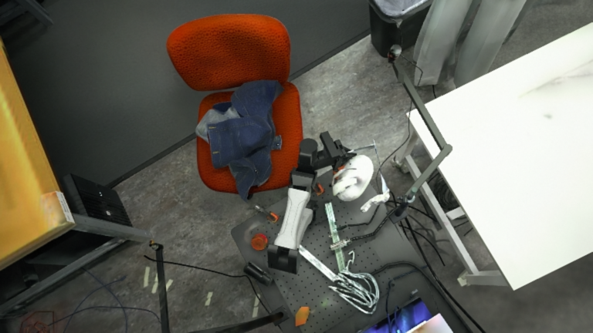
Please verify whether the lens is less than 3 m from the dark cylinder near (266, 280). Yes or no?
Yes
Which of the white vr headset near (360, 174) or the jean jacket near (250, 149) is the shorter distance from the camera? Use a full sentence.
Of the white vr headset near (360, 174) and the jean jacket near (250, 149), nearest the camera position is the white vr headset.
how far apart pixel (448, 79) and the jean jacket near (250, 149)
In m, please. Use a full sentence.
The distance separating pixel (448, 79) and the jean jacket near (250, 149) is roughly 1.39 m.
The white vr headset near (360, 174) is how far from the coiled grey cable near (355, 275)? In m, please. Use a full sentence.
The distance from the coiled grey cable near (355, 275) to the white vr headset near (360, 174) is 0.39 m.
